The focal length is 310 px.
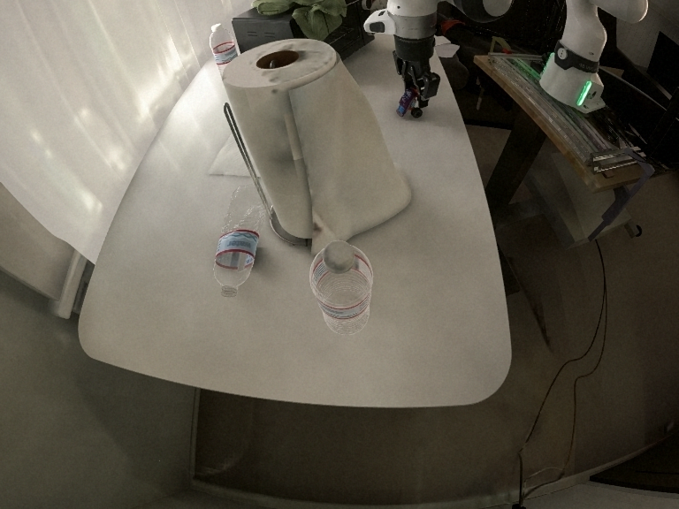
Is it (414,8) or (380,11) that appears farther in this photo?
(380,11)

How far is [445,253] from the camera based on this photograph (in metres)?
0.474

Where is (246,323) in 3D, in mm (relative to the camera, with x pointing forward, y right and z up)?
(440, -141, -105)

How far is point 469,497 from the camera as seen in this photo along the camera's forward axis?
81.9 cm

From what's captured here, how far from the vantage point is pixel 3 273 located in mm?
323

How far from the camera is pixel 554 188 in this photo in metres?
1.115

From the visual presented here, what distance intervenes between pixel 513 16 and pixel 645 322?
2.071 m

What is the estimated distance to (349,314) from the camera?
0.322 metres

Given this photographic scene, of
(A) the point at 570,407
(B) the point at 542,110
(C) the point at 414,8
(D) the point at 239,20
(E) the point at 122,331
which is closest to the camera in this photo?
(C) the point at 414,8

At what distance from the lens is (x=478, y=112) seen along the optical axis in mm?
1581

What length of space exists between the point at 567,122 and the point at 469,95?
3.603 ft

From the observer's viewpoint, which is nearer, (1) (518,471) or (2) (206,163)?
(2) (206,163)

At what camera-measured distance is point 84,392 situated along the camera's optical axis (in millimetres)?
507

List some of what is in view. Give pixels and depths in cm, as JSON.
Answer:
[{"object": "paper towel holder", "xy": [268, 209], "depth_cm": 49.6}, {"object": "white paper towel roll", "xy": [340, 165], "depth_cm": 36.9}, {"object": "purple toy car", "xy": [409, 102], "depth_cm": 59.5}, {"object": "water bottle", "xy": [349, 305], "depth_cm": 29.4}]

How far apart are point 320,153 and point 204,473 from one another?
1.242m

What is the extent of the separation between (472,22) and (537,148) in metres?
1.467

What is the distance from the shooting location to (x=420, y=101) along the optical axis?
0.573 m

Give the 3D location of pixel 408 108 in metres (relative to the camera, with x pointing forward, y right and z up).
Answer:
(0.608, 0.150, 0.320)
